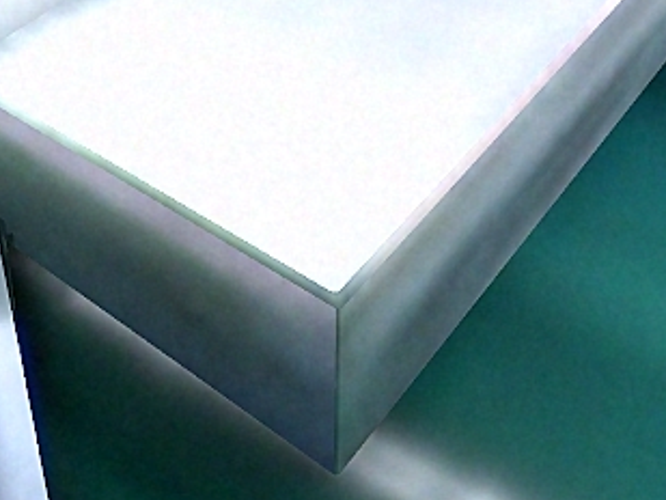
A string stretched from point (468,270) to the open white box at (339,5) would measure 7 cm.
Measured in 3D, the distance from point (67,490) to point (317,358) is 6 cm.
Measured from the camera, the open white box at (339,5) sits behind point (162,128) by 3 cm.
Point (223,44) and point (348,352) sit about 9 cm from each other.
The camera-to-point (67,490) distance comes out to 15 cm.
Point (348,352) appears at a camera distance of 13 cm.
